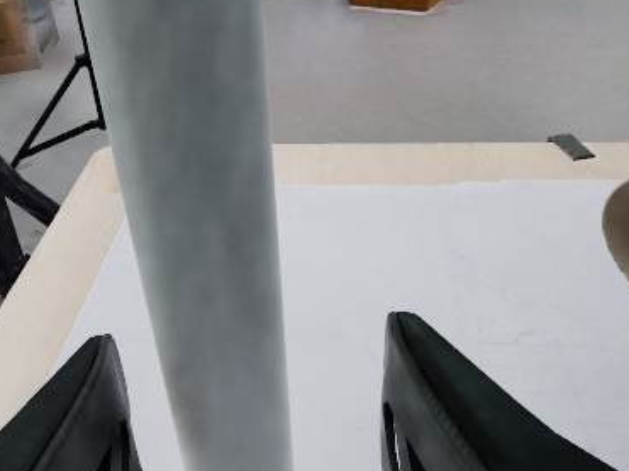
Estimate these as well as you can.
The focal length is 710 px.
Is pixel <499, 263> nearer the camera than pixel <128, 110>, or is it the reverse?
pixel <128, 110>
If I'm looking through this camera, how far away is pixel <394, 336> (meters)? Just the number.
0.091
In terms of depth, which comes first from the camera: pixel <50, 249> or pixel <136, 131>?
pixel <136, 131>
